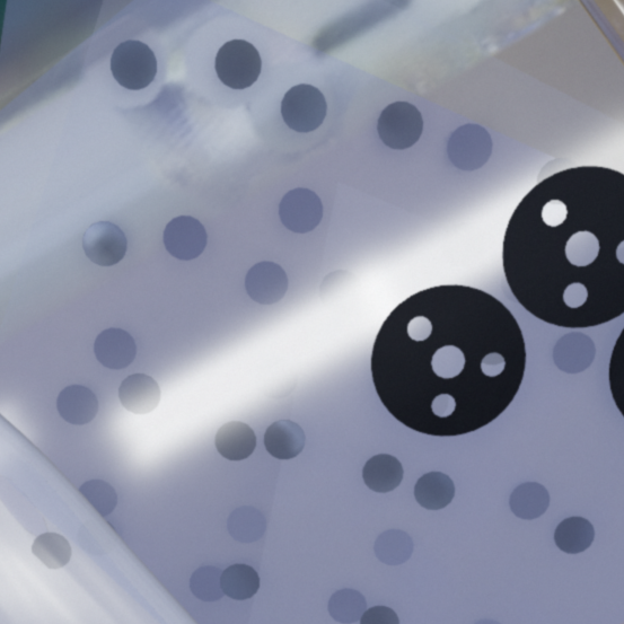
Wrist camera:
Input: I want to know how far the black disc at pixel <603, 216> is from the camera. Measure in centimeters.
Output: 19.1 cm
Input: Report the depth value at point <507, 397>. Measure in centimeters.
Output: 19.6 cm
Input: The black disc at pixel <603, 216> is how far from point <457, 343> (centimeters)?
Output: 5.5 cm
